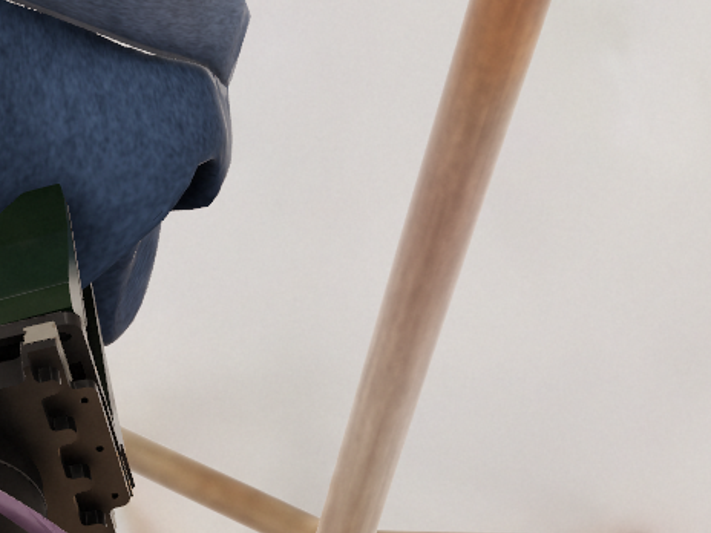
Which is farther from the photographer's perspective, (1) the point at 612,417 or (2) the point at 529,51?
(1) the point at 612,417

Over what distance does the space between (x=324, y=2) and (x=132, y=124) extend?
1.270 meters

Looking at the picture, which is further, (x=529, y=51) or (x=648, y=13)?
(x=648, y=13)

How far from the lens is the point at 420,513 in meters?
2.123

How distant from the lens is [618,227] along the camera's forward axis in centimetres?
222.8

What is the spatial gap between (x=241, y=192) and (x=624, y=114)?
0.269 meters

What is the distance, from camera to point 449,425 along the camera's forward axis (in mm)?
2152

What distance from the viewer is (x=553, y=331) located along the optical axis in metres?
2.189

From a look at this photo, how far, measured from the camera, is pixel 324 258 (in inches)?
86.43

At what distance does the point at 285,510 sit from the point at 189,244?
31.1cm

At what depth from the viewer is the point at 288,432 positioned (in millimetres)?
2138

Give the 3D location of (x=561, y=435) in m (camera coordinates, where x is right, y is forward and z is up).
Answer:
(0.133, 2.157, -0.109)

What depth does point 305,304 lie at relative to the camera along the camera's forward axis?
217.9 centimetres

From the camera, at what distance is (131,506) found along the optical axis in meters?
2.105

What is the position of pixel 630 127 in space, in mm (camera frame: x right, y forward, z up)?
(186, 2262, 94)

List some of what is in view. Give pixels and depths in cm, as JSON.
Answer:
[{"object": "brown wooden coat rack", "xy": [463, 126], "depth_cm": 142.7}]

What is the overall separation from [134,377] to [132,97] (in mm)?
1130

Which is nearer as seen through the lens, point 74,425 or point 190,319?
point 74,425
